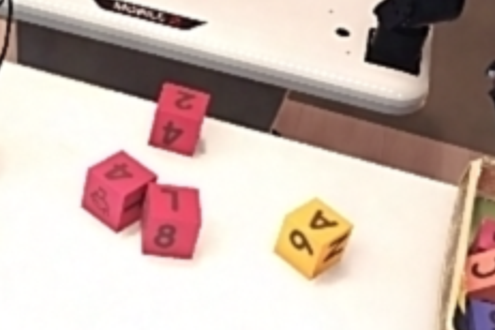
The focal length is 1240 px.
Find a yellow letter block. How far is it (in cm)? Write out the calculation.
Position in the image: (307, 226)
Edge pixels: (291, 266), (333, 210)
Size in the image = √((333 − 291)² + (266 − 210)²) = 70 px
Actual size ≈ 6.8 cm
Distance from the camera = focal length × actual size / size in the image = 1240 × 6.8 / 70 = 120.5 cm
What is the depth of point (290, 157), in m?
1.333
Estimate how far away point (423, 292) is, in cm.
121.1
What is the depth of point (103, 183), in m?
1.174
